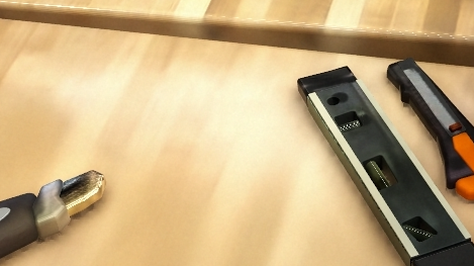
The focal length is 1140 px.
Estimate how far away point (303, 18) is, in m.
0.947
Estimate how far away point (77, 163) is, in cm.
84.7
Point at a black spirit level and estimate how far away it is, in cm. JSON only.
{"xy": [416, 198], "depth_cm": 75.9}
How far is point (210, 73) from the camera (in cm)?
90.6
